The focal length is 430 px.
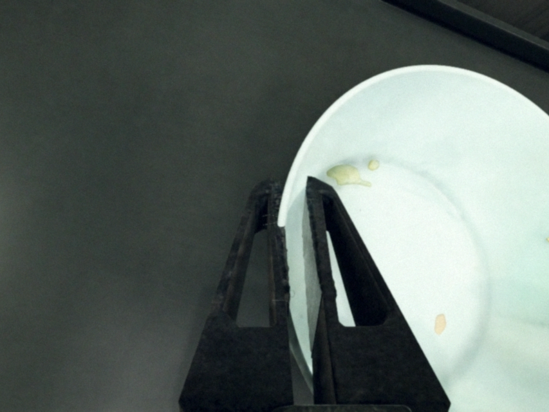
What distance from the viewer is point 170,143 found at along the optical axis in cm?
16.3

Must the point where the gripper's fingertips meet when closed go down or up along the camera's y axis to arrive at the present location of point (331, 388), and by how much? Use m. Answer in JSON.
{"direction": "down", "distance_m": 0.031}

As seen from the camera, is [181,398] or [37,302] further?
[37,302]

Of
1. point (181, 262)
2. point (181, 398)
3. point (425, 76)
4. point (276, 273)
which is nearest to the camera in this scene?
point (181, 398)

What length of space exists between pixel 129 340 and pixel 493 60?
0.217m

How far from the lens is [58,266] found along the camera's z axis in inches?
5.59

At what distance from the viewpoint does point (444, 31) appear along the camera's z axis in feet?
0.721

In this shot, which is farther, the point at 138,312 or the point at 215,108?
the point at 215,108

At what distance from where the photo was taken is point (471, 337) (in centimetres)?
16.5

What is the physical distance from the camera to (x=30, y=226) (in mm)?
142

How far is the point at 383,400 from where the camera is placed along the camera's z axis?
64 mm

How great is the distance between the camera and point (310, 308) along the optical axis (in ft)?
0.318

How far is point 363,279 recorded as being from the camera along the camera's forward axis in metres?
0.093

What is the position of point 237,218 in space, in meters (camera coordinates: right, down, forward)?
(-0.014, 0.005, 0.165)

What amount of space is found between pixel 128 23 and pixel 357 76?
0.100 meters

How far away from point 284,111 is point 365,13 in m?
0.070

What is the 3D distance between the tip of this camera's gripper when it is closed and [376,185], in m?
0.056

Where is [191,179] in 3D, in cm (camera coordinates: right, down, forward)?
(-3.1, -1.0, 16.3)

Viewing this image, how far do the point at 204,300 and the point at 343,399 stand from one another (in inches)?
3.83

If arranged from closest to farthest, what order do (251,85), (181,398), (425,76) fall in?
(181,398) < (425,76) < (251,85)

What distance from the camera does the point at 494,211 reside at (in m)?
0.166

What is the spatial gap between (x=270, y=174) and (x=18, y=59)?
0.332ft

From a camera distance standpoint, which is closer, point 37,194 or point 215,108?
point 37,194

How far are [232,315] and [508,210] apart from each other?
0.121 m

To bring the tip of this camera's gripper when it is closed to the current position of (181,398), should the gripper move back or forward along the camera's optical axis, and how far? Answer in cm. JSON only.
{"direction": "back", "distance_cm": 6.0}

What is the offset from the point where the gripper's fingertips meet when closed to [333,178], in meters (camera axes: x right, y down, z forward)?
(0.018, -0.007, 0.038)

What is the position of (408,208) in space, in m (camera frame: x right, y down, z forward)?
(0.052, 0.001, 0.169)
